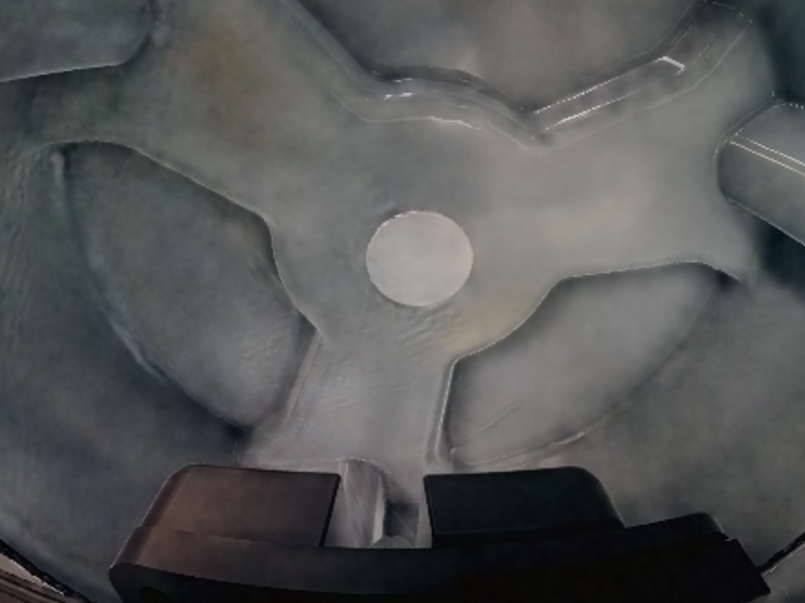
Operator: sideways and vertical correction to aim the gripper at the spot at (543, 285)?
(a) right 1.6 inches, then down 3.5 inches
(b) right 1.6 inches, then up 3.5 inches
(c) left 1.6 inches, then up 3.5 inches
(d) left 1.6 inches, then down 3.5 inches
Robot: b
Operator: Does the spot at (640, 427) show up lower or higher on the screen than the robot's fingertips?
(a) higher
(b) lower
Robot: a
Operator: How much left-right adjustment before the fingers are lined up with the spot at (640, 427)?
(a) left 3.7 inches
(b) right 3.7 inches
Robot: b
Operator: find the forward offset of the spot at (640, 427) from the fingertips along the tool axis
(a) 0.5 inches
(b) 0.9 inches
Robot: b
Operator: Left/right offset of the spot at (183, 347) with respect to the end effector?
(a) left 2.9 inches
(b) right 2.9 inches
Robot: a
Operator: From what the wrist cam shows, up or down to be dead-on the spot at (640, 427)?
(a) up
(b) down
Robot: a
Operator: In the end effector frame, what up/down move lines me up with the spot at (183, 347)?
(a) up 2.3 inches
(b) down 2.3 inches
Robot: a
